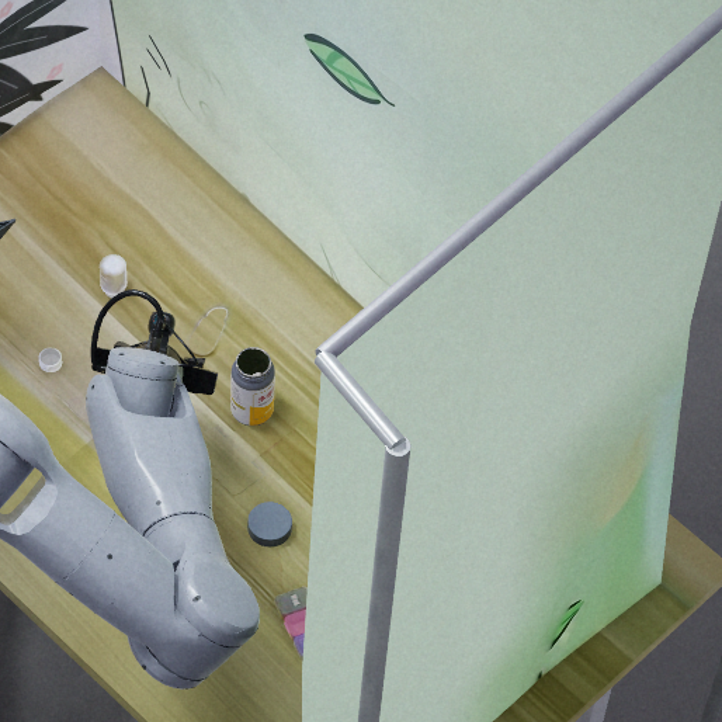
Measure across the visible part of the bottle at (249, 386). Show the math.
Real size ≈ 5.2 cm
Endpoints: (230, 386), (274, 386)
Apparent size = 274 - 230 = 44 px
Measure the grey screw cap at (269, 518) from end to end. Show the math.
Real size ≈ 5.5 cm
Endpoints: (269, 501), (269, 547)
Apparent size = 547 - 501 = 46 px
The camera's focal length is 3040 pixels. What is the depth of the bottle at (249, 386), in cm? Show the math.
Depth = focal length × real size / apparent size = 3040 × 5.2 / 44 = 359.3 cm
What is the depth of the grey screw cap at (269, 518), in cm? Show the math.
Depth = focal length × real size / apparent size = 3040 × 5.5 / 46 = 363.5 cm
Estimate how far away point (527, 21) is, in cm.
300.0
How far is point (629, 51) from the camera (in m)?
2.90
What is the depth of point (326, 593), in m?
2.81
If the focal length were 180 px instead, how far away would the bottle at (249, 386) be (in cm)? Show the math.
Depth = focal length × real size / apparent size = 180 × 5.2 / 44 = 21.3 cm
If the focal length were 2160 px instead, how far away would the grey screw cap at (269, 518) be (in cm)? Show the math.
Depth = focal length × real size / apparent size = 2160 × 5.5 / 46 = 258.3 cm
